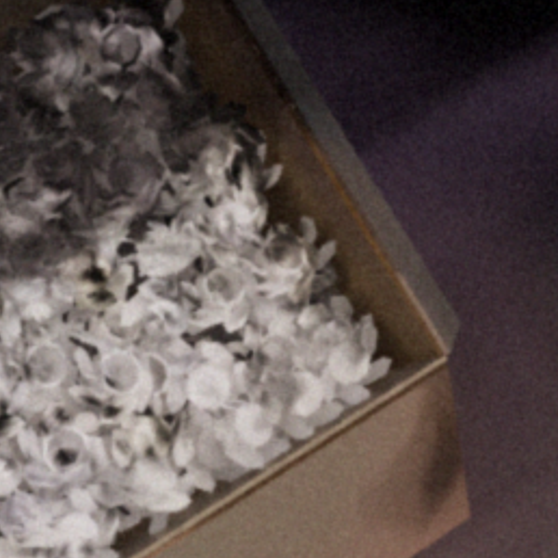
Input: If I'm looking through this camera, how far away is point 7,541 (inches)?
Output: The z-distance from the camera to point 7,541 is 32.3 inches.
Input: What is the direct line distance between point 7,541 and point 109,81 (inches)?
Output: The 3D distance between point 7,541 and point 109,81 comes to 10.7 inches.
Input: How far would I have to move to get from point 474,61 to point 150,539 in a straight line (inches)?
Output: The segment joining point 474,61 and point 150,539 has a length of 22.4 inches.
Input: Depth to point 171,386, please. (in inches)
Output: Relative to the camera, point 171,386 sits at a depth of 33.7 inches.
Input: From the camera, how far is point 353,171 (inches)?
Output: The distance from the camera to point 353,171 comes out to 35.9 inches.
